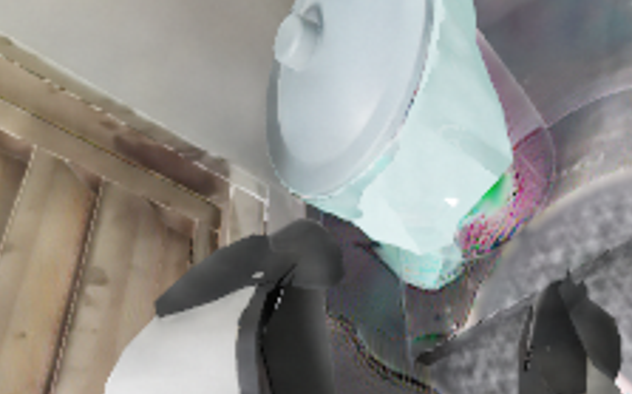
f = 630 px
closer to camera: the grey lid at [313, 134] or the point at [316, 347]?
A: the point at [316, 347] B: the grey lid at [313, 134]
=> A: the point at [316, 347]
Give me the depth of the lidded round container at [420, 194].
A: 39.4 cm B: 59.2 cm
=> A: 39.4 cm
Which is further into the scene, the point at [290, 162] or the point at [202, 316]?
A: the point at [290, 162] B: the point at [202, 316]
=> A: the point at [290, 162]
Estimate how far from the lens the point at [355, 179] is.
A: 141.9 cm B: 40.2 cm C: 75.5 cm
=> B: 40.2 cm
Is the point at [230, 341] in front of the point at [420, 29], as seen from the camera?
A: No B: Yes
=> B: Yes
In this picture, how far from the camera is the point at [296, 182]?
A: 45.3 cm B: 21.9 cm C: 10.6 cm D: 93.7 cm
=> A: 45.3 cm
